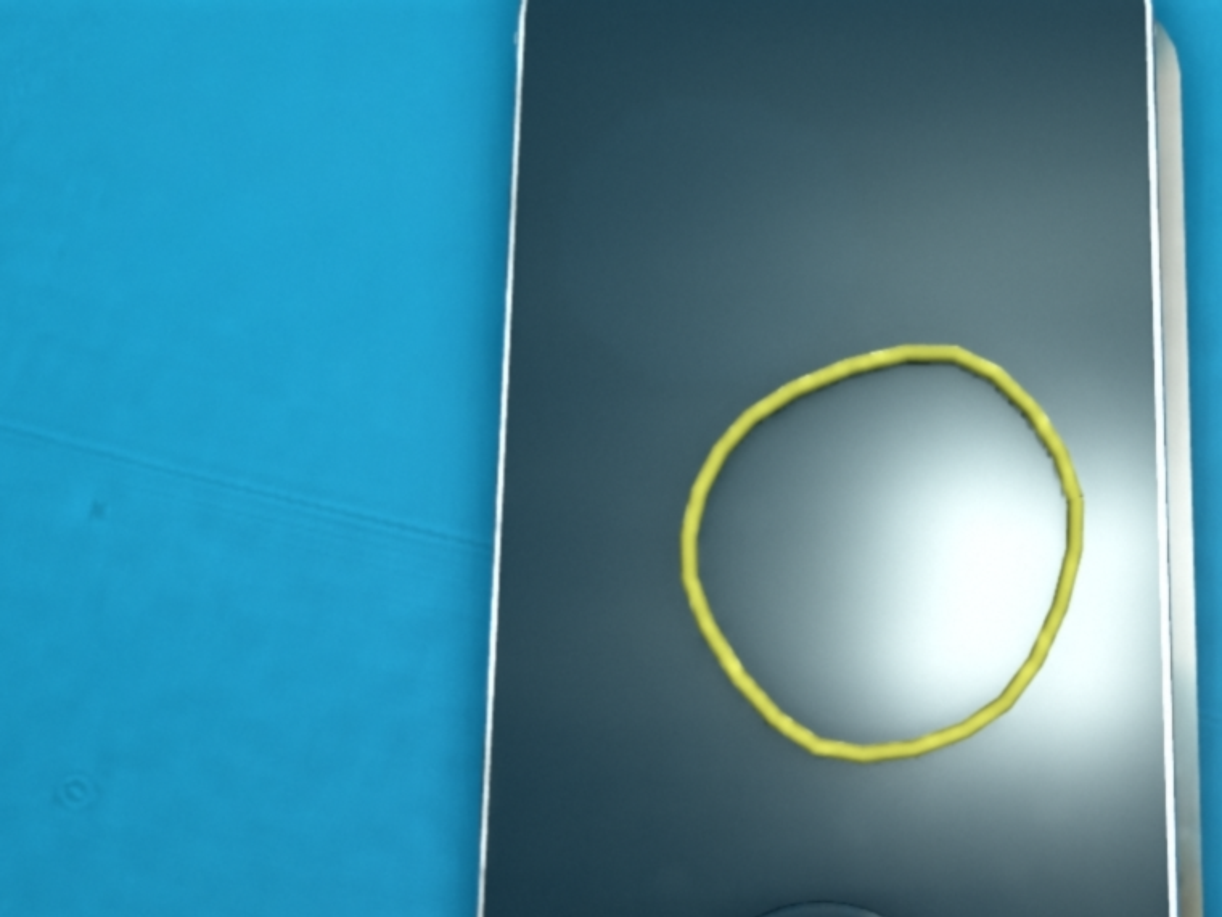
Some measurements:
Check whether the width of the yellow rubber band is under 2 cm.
No
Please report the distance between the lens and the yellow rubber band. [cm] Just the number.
17.9
